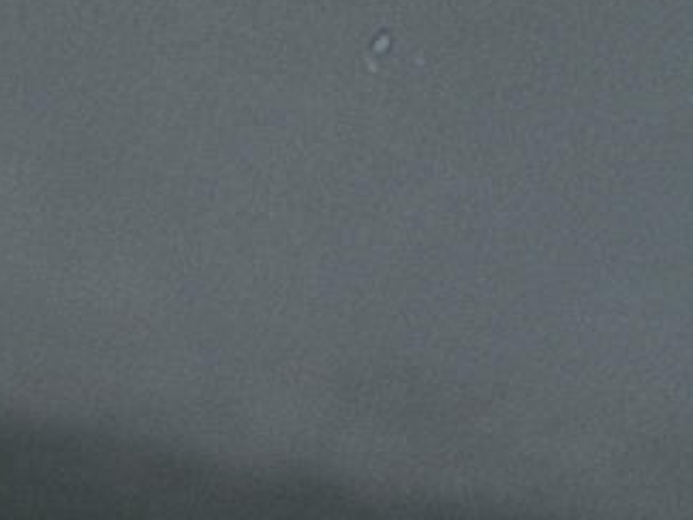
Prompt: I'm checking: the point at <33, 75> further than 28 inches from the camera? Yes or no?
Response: No

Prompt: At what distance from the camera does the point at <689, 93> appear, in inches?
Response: 20.6 inches

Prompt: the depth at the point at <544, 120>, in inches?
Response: 20.7 inches

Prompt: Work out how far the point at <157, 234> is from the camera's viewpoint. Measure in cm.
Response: 54.2 centimeters

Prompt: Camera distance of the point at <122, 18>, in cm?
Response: 49.7 centimeters

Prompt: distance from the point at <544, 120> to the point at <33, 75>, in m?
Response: 0.242 meters

